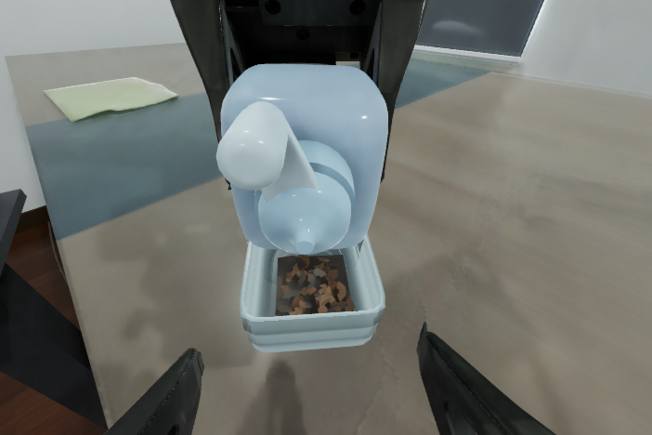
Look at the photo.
Q1. State whether the spot at (285,309) appears left or right of the gripper.
A1. left

Q2. does the tool need to go right to center on the spot at (229,124)
(Y/N)
A2. N

Q3. In the gripper's own coordinates, how far up or down is the light blue container at (328,155) from its approach axis?
A3. up: 6.9 cm

Q4. Sideways move to line up with the light blue container at (328,155), please.
A4. right: 0.5 cm

